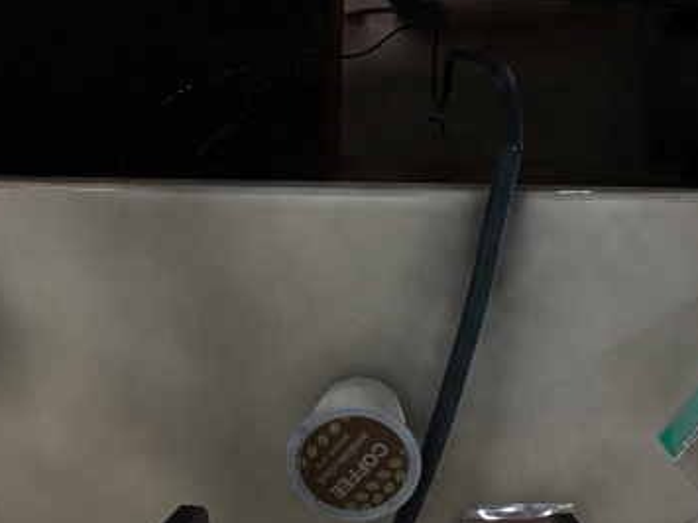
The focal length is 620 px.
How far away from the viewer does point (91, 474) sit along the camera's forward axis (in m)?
0.285

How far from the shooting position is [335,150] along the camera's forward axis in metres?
1.103

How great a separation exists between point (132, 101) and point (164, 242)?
3.174 ft

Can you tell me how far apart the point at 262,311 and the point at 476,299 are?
0.089 m

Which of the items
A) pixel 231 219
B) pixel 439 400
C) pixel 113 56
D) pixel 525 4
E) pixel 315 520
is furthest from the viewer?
pixel 113 56

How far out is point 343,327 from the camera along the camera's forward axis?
0.258 metres

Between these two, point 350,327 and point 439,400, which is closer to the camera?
point 439,400

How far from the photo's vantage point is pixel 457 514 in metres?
0.271

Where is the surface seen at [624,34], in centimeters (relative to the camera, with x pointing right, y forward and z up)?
(50.6, 101.6, 41.4)

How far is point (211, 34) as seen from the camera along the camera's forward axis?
1.080 m

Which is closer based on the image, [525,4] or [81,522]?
[81,522]

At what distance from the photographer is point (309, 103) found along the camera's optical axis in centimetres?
108.9

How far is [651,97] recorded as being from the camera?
40.69 inches

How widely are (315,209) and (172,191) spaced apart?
0.202 feet

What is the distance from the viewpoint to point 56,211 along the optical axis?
0.260m

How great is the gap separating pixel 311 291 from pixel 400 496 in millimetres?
89

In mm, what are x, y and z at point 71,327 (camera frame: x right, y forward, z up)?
(-128, 270, -33)
